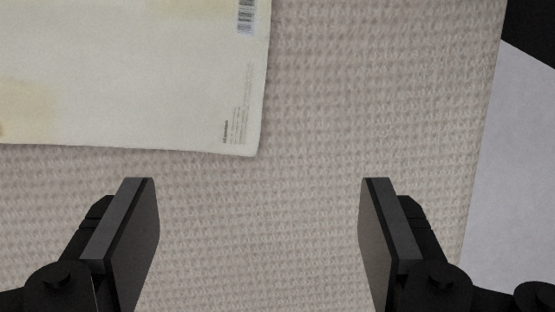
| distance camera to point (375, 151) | 41.7 centimeters |
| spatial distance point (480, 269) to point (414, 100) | 121.9 centimeters |
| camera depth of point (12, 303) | 9.6 centimeters |
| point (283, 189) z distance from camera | 42.9 centimeters |
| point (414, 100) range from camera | 39.7 centimeters |
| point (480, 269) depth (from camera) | 144.6 centimeters |
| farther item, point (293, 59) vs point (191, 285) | point (191, 285) |
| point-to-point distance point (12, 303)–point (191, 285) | 39.1 centimeters |
